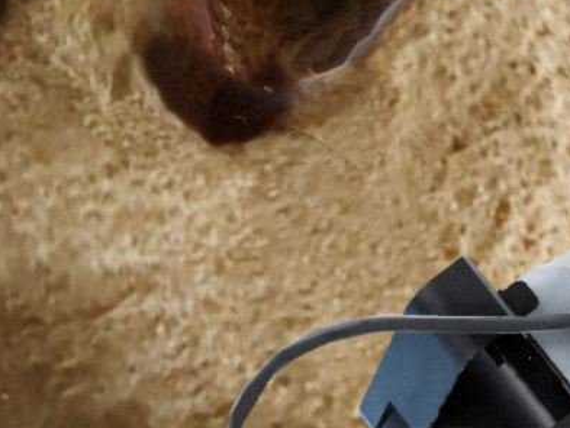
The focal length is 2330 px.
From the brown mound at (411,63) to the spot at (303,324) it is 0.5 feet.
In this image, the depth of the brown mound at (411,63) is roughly 4.4 feet.
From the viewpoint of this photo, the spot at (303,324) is 4.4 feet away.
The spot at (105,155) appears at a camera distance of 4.3 feet.
